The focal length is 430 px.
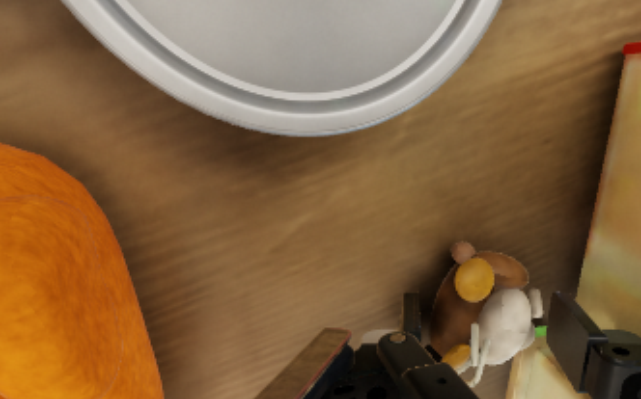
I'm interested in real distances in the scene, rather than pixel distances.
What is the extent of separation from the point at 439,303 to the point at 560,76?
0.290ft

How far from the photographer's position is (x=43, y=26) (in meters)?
0.134

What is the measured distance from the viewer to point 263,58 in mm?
105

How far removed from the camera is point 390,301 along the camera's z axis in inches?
6.35

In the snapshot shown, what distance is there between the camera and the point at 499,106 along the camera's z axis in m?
0.146

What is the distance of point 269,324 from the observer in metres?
0.159

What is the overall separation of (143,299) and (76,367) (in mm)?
58

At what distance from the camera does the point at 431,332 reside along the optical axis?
15.2 centimetres

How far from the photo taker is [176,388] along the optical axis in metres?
0.163

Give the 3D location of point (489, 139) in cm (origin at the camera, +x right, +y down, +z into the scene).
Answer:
(6.1, -1.9, 14.9)

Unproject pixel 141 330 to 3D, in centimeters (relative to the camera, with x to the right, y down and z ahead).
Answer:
(-5.0, 4.2, 13.8)

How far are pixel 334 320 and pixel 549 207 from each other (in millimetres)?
94

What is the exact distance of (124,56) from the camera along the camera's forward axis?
10.2cm

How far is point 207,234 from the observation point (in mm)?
149

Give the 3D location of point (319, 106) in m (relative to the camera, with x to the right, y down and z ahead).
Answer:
(0.002, -0.018, 0.106)

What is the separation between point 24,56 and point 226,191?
0.177ft

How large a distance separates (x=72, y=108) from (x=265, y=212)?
0.054m
